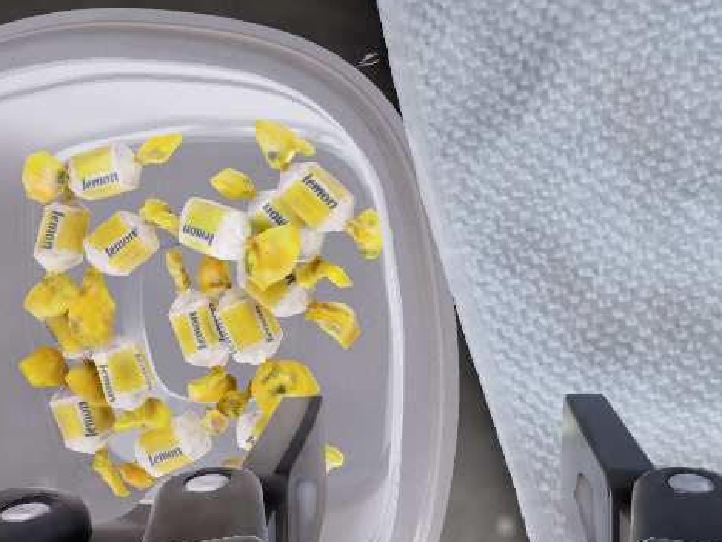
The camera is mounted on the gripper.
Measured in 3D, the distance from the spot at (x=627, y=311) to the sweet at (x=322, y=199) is 9.6cm.
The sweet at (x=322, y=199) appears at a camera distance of 22.5cm.
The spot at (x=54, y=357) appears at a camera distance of 26.4cm.
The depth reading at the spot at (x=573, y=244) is 21.3cm.
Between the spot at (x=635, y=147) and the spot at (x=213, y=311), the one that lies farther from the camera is the spot at (x=213, y=311).
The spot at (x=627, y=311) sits 21.0cm from the camera.
